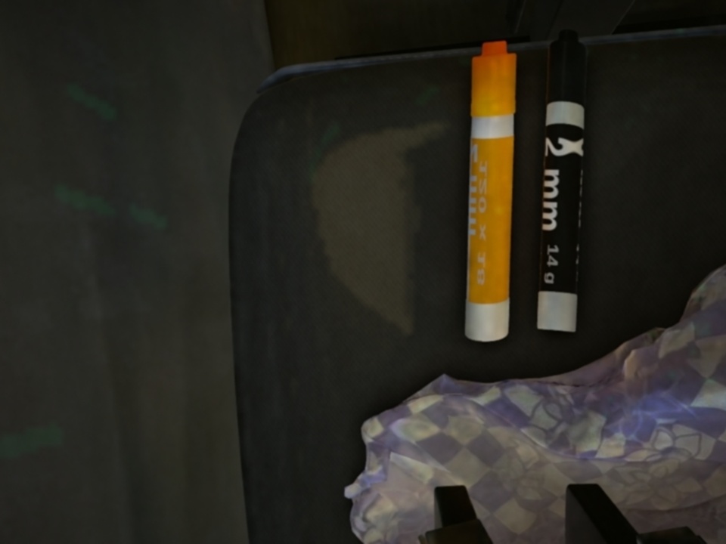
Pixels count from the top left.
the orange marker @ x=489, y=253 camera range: 12.1 in
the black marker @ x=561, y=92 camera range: 11.5 in
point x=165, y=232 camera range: 23.1 in
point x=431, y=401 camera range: 12.6 in
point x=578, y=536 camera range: 5.9 in
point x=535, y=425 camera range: 11.1 in
